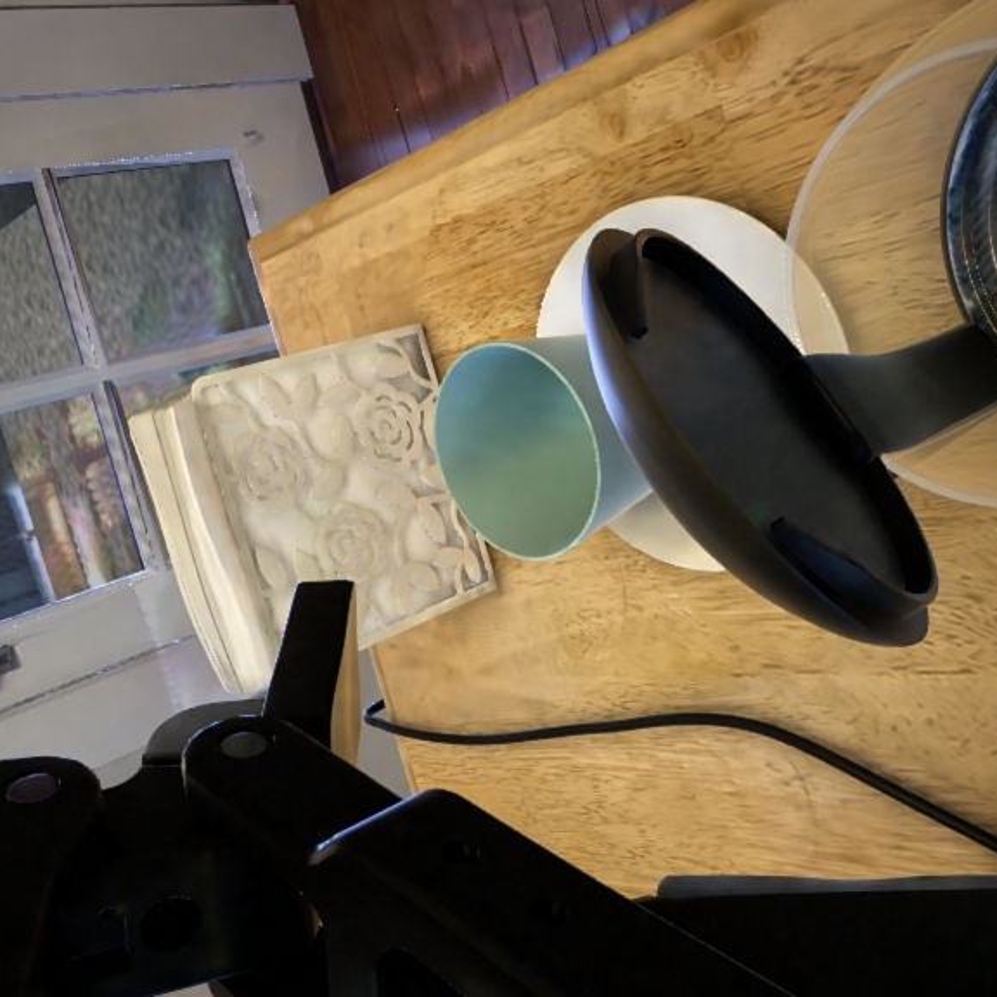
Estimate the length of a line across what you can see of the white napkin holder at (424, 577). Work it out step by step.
Actual size ~ 15.7 cm
Edge pixels: (287, 355), (371, 645)
Size in pixels = sqrt((371 - 287)**2 + (645 - 355)**2) = 302 px
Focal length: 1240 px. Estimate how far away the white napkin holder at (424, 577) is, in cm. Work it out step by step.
Distance = focal length * actual size / size in pixels = 1240 * 15.7 / 302 = 64.5 cm
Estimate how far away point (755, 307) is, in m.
0.313
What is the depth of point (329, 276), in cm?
74.8
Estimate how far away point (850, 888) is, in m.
0.097
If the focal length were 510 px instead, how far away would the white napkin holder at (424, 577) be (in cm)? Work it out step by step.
Distance = focal length * actual size / size in pixels = 510 * 15.7 / 302 = 26.5 cm
